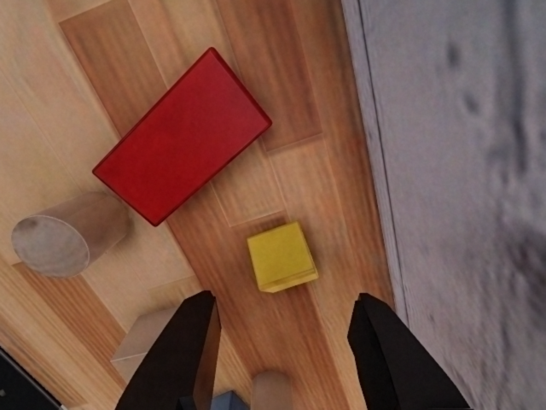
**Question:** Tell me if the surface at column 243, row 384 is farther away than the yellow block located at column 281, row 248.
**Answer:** Yes.

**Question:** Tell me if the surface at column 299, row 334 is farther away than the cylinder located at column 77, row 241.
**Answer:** Yes.

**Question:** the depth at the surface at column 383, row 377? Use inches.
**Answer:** 2.5 inches.

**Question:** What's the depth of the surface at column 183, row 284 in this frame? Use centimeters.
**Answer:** 13.5 centimeters.

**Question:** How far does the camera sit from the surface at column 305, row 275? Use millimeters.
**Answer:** 112 millimeters.

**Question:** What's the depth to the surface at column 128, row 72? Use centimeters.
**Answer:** 9.7 centimeters.

